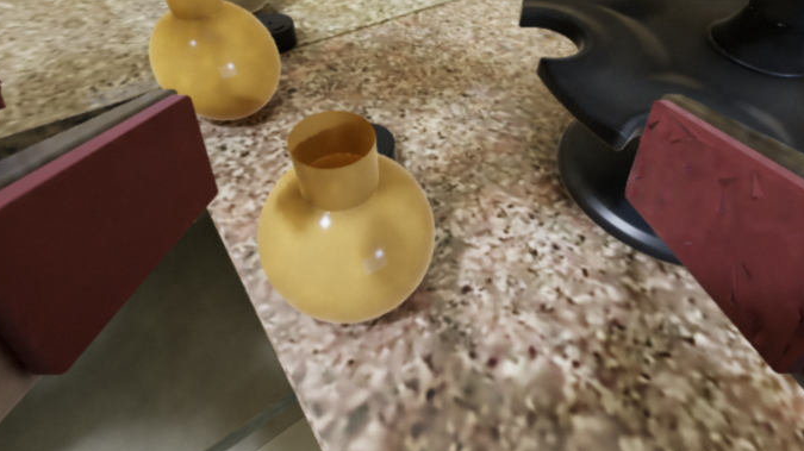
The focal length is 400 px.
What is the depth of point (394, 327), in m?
0.20
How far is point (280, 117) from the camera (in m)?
0.30
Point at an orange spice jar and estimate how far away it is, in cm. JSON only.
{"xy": [226, 39], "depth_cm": 24.6}
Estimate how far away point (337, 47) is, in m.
0.37
